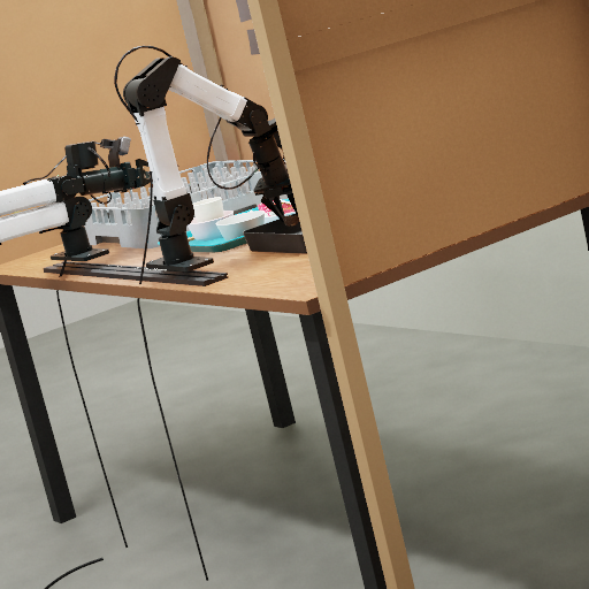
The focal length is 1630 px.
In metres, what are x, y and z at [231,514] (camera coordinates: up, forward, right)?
(-0.574, 4.254, -0.163)

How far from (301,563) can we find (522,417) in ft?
3.119

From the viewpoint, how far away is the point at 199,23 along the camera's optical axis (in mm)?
4634

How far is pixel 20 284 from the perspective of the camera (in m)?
4.132

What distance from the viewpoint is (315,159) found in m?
3.045

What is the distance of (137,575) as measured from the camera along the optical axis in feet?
13.057

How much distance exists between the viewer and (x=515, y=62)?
330.5 centimetres

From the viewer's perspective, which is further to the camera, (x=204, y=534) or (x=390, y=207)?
(x=204, y=534)

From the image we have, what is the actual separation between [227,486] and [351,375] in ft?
4.966

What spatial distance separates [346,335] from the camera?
3.048 meters

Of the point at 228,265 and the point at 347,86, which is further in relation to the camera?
the point at 228,265

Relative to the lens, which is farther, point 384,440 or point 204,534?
point 384,440

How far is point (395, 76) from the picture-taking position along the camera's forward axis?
3.138m

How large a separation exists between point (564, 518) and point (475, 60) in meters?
1.102

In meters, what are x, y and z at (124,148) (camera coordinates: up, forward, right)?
(0.355, 3.982, -0.414)

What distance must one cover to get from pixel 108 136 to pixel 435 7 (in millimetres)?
1583

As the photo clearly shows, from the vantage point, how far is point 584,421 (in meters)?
4.317
